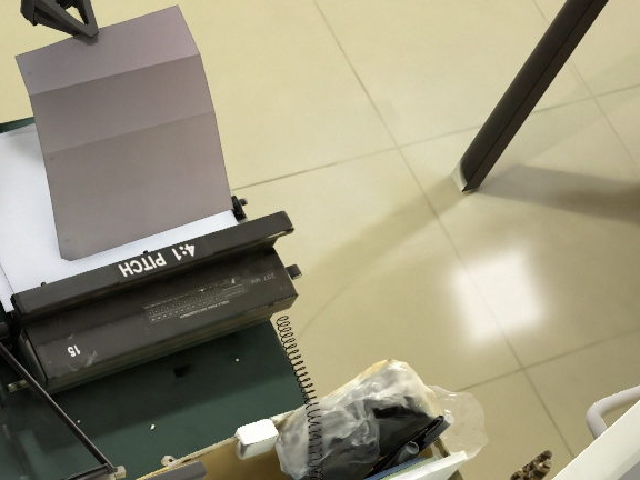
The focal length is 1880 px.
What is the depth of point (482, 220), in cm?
360.7
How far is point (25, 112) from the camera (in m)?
3.39
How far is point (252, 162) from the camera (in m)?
3.50
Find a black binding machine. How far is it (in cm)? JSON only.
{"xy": [91, 317], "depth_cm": 225.0}
